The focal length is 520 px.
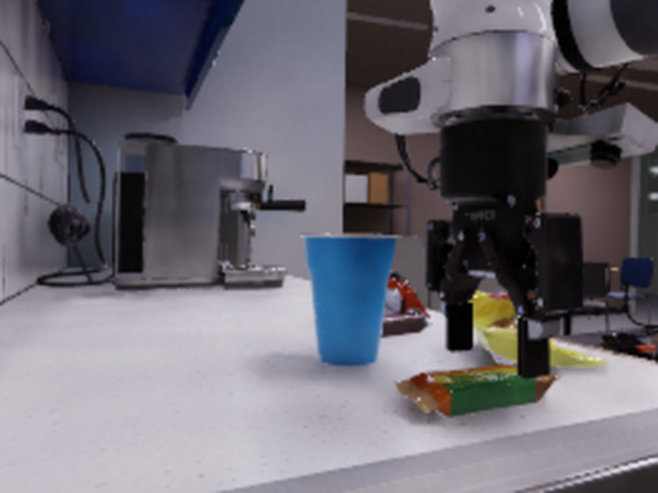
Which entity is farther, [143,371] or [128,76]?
[128,76]

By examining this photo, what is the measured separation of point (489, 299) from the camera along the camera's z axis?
0.523 metres

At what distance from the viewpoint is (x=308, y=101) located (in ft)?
7.020

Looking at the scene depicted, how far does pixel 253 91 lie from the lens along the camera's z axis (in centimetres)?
206.4

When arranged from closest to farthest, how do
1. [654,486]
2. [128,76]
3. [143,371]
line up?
[654,486]
[143,371]
[128,76]

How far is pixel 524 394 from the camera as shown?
13.64 inches

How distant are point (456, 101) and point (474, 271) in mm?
119

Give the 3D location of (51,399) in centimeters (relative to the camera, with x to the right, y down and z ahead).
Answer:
(-18.9, 10.6, 38.7)

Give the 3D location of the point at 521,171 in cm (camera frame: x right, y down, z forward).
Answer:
(12.5, -4.8, 32.3)

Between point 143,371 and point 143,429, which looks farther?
point 143,371

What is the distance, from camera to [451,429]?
12.27 inches

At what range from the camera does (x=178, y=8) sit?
1.219 m

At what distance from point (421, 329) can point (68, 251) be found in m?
1.572

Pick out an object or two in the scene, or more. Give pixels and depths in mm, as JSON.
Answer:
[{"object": "blue cup", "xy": [349, 336], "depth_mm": 465}, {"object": "filter holder", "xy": [236, 201], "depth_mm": 1164}, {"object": "silver espresso machine", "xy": [156, 208], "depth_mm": 1070}, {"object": "drip tray", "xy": [258, 279], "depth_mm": 1123}, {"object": "oat bar", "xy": [444, 389], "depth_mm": 330}]

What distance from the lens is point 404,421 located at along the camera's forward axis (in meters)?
0.326

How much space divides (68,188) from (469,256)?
1.781 meters

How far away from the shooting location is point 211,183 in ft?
3.616

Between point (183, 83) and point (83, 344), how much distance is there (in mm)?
1412
